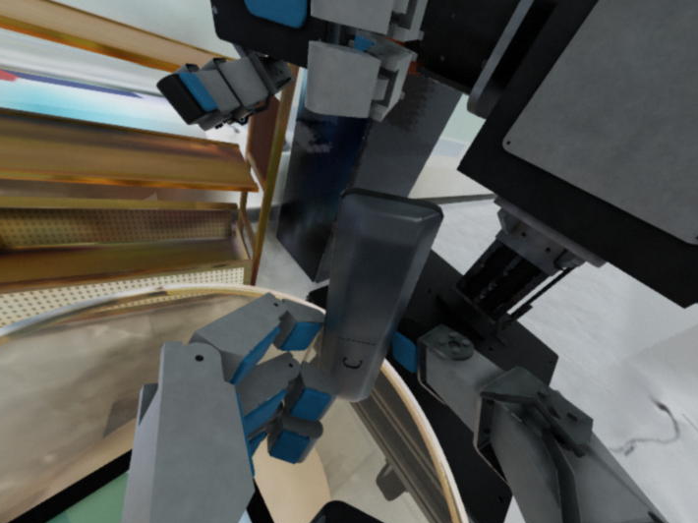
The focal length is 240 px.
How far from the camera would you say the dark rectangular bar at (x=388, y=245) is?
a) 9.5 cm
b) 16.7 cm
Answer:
a
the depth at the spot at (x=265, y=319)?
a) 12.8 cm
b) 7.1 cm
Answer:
a
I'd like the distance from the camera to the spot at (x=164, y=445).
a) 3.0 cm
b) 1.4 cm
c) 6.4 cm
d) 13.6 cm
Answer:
c
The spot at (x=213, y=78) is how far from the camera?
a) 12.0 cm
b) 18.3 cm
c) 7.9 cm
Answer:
b
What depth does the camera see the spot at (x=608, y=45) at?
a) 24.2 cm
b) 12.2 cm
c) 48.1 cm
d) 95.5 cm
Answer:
a
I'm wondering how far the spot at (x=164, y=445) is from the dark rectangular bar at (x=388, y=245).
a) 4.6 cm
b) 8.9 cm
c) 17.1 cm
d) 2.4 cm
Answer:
b
